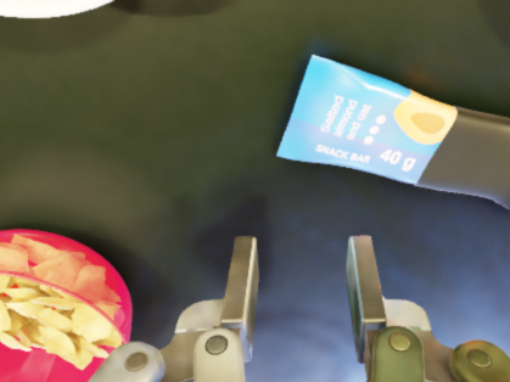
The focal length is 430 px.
Input: Going 20 millimetres along the direction the fingers point: short of the pale yellow square snack at <49, 315> still?
Output: Yes.
Input: Going 35 millimetres along the direction the fingers point: short of the snack bar packet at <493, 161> still?
Output: Yes.
Input: Going 150 millimetres along the direction the fingers point: short of the spot at pixel <475, 41> still?
Output: No.
Input: Going 50 millimetres along the direction the fingers point: short of the spot at pixel <273, 86> still?
Output: Yes.
